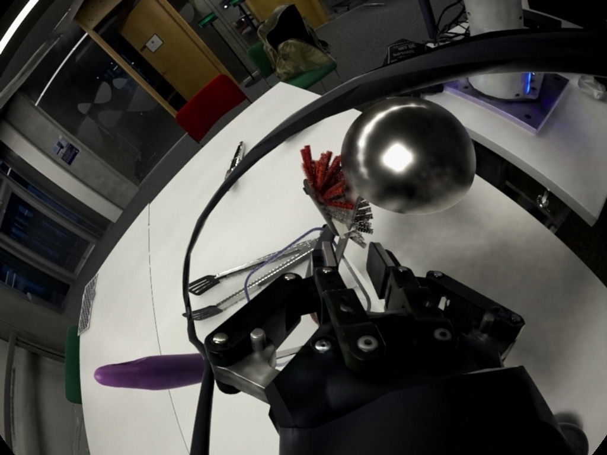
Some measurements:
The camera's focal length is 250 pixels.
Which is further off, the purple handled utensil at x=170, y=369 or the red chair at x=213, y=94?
red chair
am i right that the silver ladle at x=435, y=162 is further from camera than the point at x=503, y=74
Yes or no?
No.
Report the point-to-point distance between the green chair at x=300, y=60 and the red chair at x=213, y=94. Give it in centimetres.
62.6
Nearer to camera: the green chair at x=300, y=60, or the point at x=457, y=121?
point at x=457, y=121
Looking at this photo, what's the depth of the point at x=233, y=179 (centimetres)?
7.6
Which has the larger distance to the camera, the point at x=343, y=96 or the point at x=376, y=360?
point at x=376, y=360
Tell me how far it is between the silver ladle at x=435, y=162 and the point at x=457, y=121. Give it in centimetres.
3.8
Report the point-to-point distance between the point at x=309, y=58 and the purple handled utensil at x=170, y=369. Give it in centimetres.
172.8
